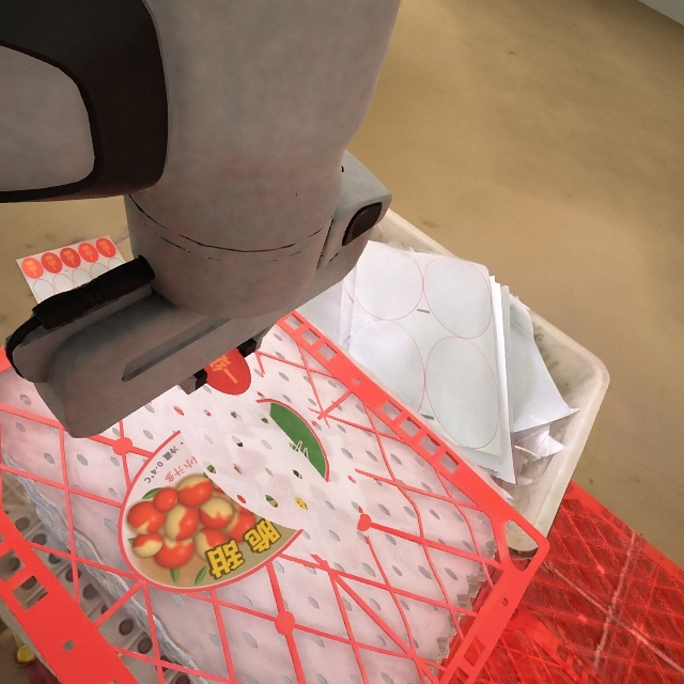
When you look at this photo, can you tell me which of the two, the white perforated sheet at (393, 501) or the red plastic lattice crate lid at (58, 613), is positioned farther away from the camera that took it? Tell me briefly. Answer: I'd go with the white perforated sheet.
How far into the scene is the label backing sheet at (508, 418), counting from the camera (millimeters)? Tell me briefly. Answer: The label backing sheet at (508, 418) sits about 667 mm away.
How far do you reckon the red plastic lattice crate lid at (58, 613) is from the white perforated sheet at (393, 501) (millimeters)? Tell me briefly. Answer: Close to 233 mm.
